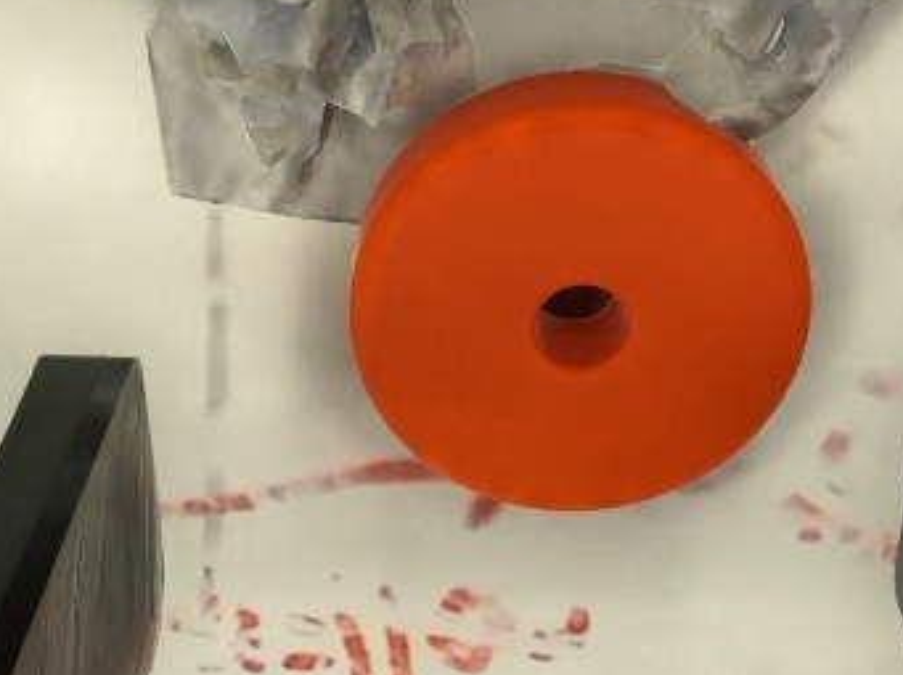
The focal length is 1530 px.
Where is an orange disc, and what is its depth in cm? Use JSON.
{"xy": [538, 387], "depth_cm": 12.5}
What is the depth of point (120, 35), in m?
0.12
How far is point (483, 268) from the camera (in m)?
0.12
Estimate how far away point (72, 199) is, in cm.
12.8
